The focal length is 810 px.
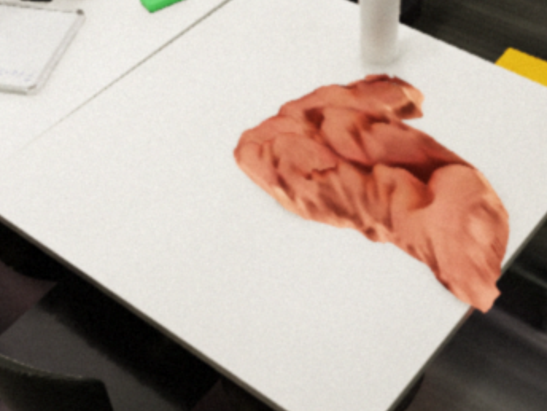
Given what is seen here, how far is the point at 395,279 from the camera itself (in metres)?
1.382

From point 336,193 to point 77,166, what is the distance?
1.672ft

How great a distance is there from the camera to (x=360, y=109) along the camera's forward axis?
1.666 meters

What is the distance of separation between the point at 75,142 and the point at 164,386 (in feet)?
1.683

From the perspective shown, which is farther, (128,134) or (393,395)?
(128,134)

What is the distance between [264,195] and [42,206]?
1.352ft

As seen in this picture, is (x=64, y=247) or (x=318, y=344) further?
(x=64, y=247)

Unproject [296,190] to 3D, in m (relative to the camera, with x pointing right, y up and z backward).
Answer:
(0.045, 0.026, -1.511)

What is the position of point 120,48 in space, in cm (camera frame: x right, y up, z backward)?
(-32.9, 33.7, -187.8)

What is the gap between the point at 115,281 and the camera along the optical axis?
1434 millimetres

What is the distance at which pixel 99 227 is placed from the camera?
4.998 ft

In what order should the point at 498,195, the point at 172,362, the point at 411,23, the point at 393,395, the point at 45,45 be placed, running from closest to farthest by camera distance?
the point at 393,395
the point at 498,195
the point at 172,362
the point at 45,45
the point at 411,23

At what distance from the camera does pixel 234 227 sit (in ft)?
4.907

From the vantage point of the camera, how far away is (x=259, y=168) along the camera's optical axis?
1.562 meters

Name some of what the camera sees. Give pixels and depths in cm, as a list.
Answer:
- chair [69,391]: 129.3 cm
- red cloth [439,204]: 144.0 cm
- white bottle [380,42]: 172.9 cm

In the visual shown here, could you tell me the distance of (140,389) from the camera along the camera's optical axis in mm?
1599

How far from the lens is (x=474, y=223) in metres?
1.408

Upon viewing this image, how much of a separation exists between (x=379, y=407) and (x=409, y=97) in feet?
2.308
